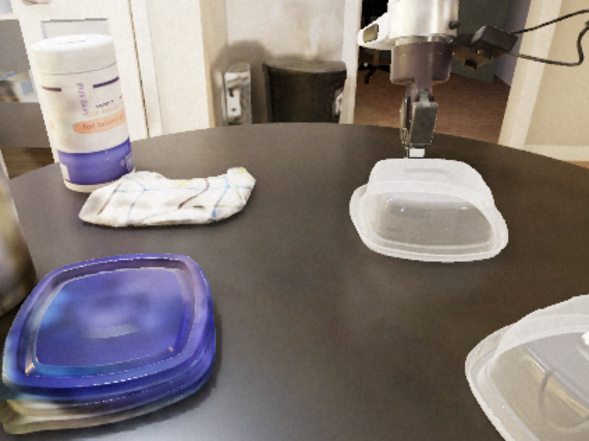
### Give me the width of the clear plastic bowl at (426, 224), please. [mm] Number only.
175

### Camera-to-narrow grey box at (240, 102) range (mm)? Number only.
2324

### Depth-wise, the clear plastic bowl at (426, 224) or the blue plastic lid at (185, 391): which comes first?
blue plastic lid

